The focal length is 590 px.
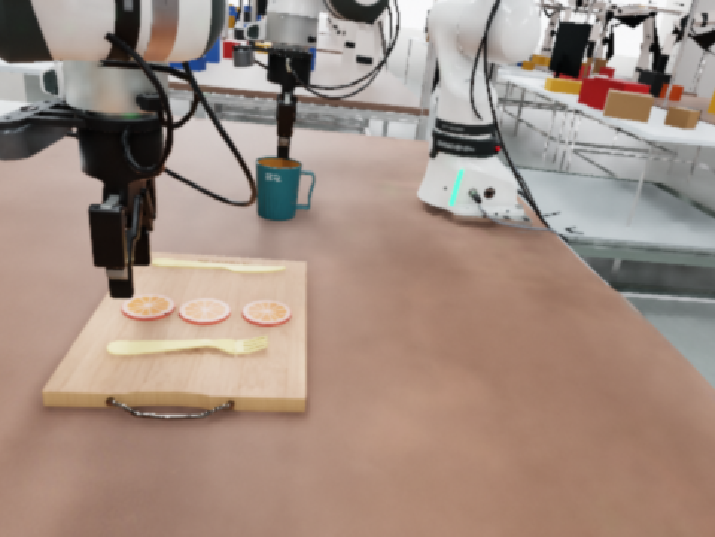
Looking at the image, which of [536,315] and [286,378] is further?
[536,315]

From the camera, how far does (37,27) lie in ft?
1.29

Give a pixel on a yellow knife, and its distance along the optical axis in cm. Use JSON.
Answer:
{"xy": [265, 270], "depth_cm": 81.5}

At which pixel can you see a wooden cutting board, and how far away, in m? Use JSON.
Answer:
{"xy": [286, 361], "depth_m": 0.625}

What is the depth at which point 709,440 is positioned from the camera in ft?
1.96

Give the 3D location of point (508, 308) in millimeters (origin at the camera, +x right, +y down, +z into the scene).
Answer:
(215, 56, 835)

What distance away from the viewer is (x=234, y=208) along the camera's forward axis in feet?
3.61

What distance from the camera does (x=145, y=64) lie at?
1.421 ft

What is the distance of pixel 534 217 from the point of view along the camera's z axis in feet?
4.10

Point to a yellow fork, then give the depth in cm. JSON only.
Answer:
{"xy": [142, 345], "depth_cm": 61.9}

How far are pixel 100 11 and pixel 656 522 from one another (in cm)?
57.9

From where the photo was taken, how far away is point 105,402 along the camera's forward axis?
0.56 meters

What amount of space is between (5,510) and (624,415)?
572 mm

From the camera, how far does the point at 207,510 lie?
461 mm

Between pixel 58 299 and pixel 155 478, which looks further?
pixel 58 299

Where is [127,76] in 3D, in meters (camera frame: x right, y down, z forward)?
(-0.196, -0.164, 0.518)

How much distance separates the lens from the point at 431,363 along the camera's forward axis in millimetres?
683

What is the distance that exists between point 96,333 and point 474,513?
16.70 inches

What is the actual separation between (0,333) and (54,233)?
11.53 inches

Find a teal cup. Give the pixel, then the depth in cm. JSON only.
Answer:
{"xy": [274, 185], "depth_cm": 102.8}

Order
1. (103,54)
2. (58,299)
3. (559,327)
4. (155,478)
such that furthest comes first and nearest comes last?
(559,327) → (58,299) → (155,478) → (103,54)

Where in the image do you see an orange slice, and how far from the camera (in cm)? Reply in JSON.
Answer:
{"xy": [213, 312], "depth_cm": 69.5}
